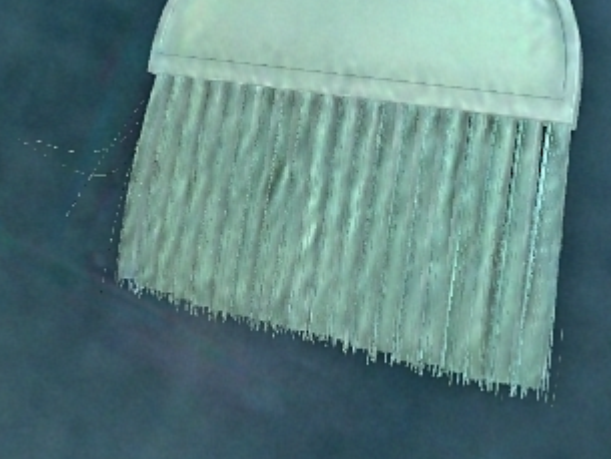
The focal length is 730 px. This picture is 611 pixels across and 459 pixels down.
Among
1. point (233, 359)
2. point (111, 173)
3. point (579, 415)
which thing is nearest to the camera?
point (579, 415)

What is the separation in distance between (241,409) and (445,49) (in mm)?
110

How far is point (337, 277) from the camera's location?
186mm

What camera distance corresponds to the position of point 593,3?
168 mm

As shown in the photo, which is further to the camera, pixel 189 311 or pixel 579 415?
pixel 189 311

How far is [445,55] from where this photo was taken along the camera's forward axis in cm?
17.6

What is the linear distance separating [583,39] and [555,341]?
0.072 m

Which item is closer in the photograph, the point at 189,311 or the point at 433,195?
the point at 433,195

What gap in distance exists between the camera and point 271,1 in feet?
0.650

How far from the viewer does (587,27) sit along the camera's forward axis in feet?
0.551

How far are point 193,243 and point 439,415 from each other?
0.266 feet

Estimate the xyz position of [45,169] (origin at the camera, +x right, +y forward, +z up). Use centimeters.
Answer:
(-8.3, 23.8, 2.0)

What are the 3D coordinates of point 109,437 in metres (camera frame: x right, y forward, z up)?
(-0.057, 0.219, -0.060)

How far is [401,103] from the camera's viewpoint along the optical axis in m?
0.180

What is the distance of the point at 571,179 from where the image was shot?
16.7 centimetres

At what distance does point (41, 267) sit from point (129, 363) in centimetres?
4.5

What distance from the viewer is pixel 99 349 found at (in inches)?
8.80
